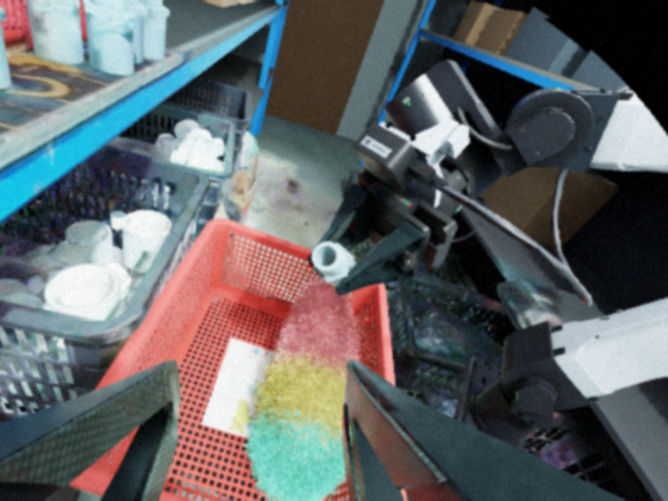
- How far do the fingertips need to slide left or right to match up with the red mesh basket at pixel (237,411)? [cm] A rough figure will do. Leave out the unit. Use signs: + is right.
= -6
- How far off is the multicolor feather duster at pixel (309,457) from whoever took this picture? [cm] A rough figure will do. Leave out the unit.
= 32
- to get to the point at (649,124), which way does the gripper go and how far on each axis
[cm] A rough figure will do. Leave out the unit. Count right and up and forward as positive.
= [26, 9, 17]
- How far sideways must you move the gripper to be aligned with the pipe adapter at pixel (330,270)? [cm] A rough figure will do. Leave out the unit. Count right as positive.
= 4
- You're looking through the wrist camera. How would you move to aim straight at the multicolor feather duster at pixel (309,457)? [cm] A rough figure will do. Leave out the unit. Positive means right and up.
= [3, -22]
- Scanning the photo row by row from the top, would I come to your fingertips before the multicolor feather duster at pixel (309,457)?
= yes
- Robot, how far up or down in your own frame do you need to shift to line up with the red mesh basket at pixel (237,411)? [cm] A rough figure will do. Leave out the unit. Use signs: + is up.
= -24
